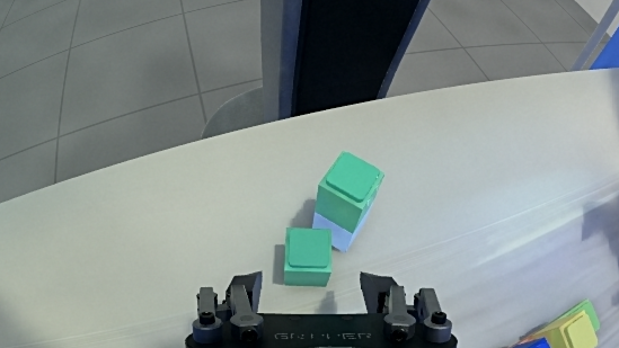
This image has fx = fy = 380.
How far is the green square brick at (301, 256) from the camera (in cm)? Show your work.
True size: about 3.1 cm
Edge pixels: (285, 256), (331, 258)
Apparent size = sqrt((331 - 285)^2 + (258 - 256)^2) = 46 px
Depth = focal length * true size / apparent size = 380 * 3.1 / 46 = 25.6 cm
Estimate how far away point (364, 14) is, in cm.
41.1
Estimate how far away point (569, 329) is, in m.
0.205
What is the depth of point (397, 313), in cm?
12.4
